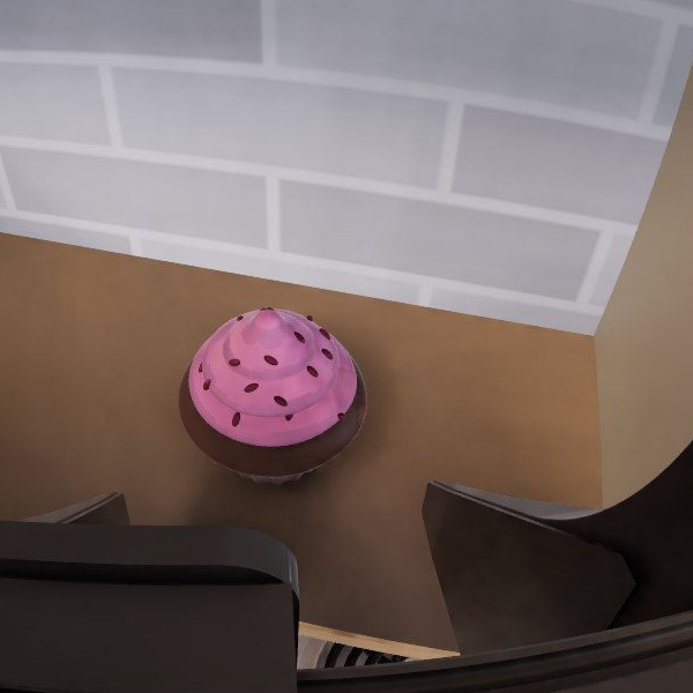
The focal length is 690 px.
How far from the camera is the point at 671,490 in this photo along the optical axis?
0.068 metres

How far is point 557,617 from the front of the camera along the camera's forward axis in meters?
0.093

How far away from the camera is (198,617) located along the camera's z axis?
0.121ft

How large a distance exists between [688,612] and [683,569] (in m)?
0.025

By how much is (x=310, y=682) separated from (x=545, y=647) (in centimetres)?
1.5

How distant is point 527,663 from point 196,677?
2.1 cm

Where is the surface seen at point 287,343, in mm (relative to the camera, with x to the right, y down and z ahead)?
(-15, -1, 169)

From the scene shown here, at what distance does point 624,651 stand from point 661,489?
3.2 centimetres

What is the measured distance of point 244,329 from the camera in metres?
0.171

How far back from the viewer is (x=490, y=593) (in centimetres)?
12.0

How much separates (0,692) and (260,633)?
15 millimetres

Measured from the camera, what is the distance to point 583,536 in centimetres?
8.7

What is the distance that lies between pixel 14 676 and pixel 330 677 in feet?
0.062

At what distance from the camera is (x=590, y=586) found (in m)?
0.083

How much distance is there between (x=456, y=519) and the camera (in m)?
0.139

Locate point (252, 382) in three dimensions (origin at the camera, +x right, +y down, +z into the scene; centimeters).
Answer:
(-2.3, 0.9, 16.8)

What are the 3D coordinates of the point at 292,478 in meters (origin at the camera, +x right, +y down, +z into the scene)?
(-0.015, 0.039, 0.198)

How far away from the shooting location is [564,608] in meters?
0.091
